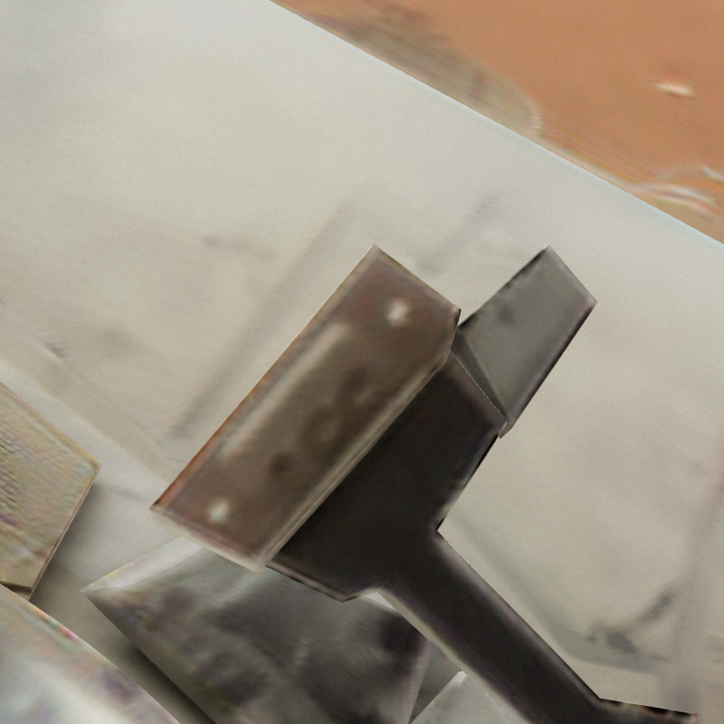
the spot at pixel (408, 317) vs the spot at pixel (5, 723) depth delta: 2.8 inches
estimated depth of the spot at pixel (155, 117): 30.3 inches
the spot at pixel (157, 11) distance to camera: 33.8 inches
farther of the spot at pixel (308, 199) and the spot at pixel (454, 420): the spot at pixel (308, 199)
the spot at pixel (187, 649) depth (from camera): 19.3 inches
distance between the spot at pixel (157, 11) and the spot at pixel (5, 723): 18.3 inches
